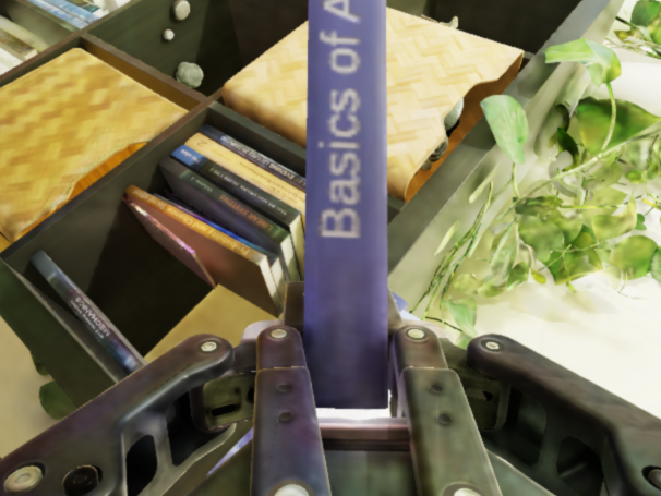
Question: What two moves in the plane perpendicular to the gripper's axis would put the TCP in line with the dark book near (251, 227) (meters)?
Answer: Move the gripper 0.083 m left and 0.084 m down.

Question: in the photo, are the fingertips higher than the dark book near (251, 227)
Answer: No.

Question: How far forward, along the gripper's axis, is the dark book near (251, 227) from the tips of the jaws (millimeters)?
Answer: 394 mm in the pointing direction.

